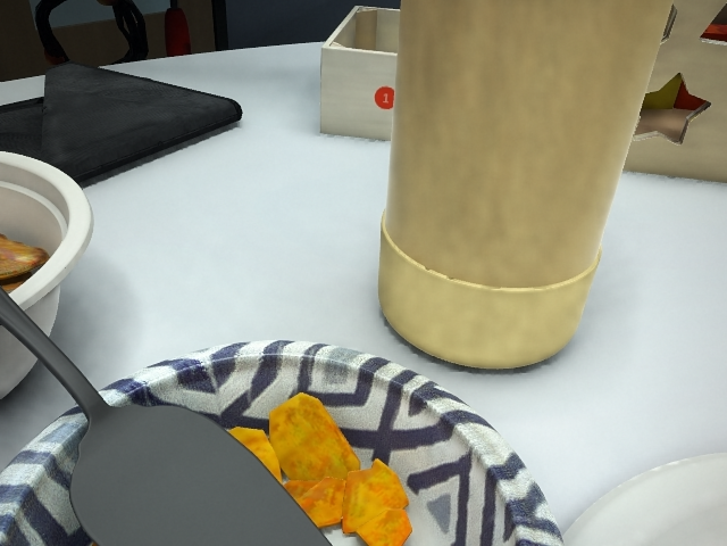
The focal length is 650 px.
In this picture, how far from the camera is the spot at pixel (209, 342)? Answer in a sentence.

Its depth is about 27.6 cm.

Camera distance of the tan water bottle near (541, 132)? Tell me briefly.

About 20.7 cm.

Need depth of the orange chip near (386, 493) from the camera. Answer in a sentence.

I'd estimate 20.6 cm.

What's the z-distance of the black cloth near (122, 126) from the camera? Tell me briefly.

About 41.6 cm.

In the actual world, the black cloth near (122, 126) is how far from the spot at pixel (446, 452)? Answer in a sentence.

The distance is about 31.9 cm.

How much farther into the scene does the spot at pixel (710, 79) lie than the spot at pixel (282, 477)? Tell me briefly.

17.9 cm farther.

